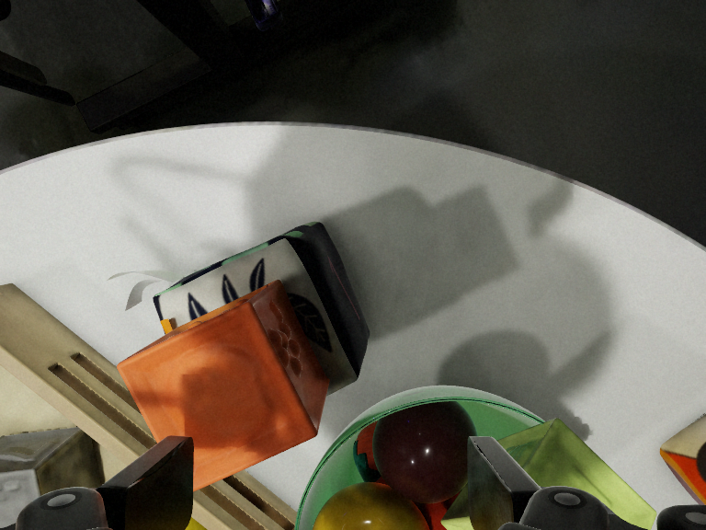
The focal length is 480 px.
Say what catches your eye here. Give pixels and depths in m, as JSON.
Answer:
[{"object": "orange block", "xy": [255, 397], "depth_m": 0.168}]

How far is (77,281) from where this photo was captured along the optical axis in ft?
0.99

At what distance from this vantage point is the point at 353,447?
28.5 cm

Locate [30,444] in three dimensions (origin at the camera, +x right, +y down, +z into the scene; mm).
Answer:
(-199, 111, 294)

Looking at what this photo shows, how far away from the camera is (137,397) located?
16.8 centimetres

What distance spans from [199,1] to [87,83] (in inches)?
20.22

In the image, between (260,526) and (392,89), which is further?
(392,89)

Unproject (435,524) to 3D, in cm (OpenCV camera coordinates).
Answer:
(4.2, 13.3, 24.4)

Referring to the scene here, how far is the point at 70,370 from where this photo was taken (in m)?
0.28

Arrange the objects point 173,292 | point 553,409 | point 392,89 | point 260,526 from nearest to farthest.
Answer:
1. point 173,292
2. point 260,526
3. point 553,409
4. point 392,89

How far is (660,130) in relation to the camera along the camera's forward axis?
98.1 centimetres

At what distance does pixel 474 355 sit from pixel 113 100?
0.88 metres

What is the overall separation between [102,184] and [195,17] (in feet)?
1.58

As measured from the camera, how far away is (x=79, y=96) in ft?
3.33

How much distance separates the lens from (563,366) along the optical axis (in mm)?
298

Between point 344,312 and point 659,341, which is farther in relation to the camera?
point 659,341

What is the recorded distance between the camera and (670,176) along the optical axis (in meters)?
0.99

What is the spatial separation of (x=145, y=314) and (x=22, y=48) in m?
1.03
